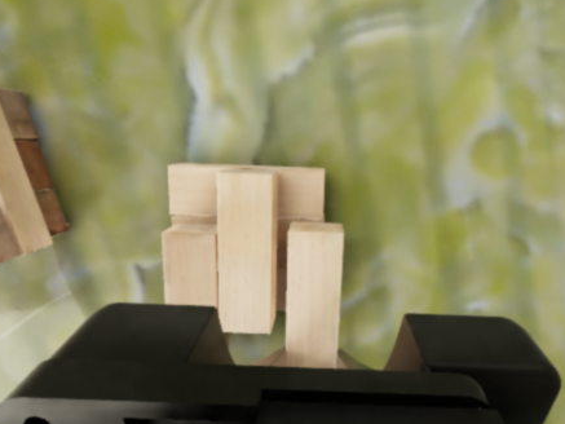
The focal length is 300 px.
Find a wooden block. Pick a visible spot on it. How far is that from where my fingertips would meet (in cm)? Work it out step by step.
Where the fingertips would meet: at (310, 354), depth ≈ 14.8 cm
Wooden block: at (310, 252), depth ≈ 13.0 cm
Forward = object depth - fingertip depth = 13.0 - 14.8 = -1.8 cm
Right of the fingertips ≈ 0.1 cm
Down from the fingertips ≈ -5.4 cm
Distance = √(forward² + right² + down²) = √((-1.8)² + 0.1² + (-5.4)²) = 5.7 cm
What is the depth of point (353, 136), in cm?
15.5
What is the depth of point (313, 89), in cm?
15.1
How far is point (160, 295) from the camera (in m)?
0.169
